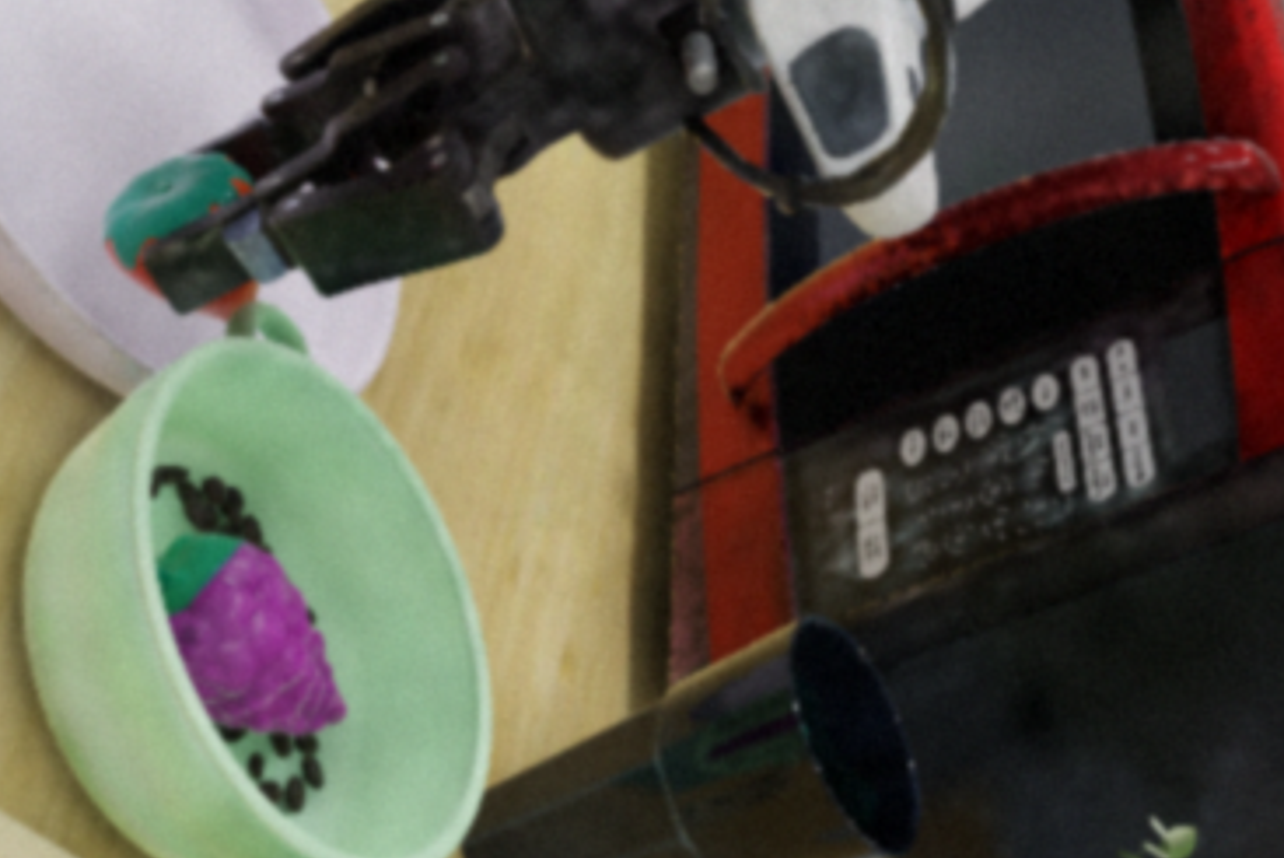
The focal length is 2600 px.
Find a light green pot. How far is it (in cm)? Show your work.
Position in the image: (418, 625)
Opposite edges: (86, 438), (448, 854)
Size in the image = sqrt((448 - 86)^2 + (854 - 438)^2) = 551 px
Real size: about 15.1 cm
Depth = focal length * real size / size in the image = 2600 * 15.1 / 551 = 71.3 cm
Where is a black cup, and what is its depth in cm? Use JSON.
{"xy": [582, 831], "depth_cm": 79.9}
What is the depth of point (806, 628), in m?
0.80
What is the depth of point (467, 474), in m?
0.93
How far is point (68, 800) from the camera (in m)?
0.68
